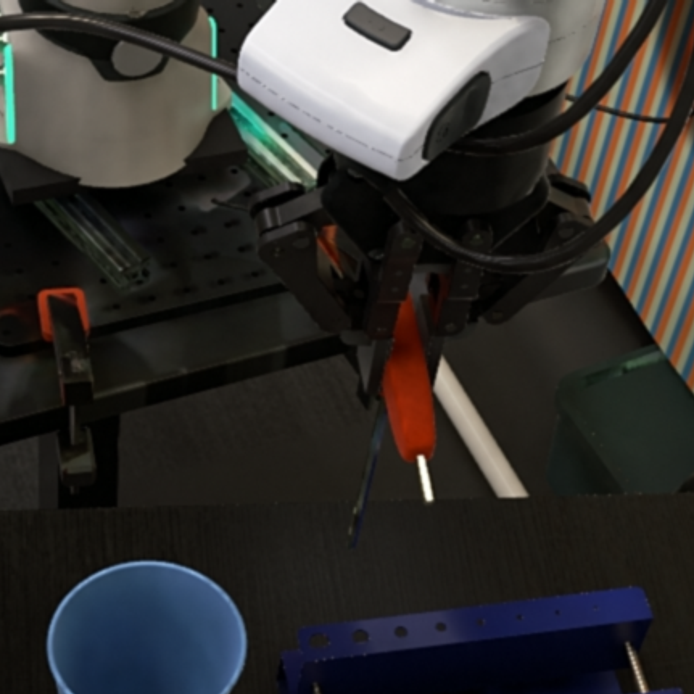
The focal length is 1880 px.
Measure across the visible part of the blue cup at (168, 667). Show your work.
Actual span ≈ 8.7 cm
Opposite edges: (50, 667), (243, 667)
Span in pixels = 243 − 50 = 193 px
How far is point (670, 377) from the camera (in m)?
2.343
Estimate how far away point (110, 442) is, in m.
1.767
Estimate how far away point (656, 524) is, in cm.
114.3
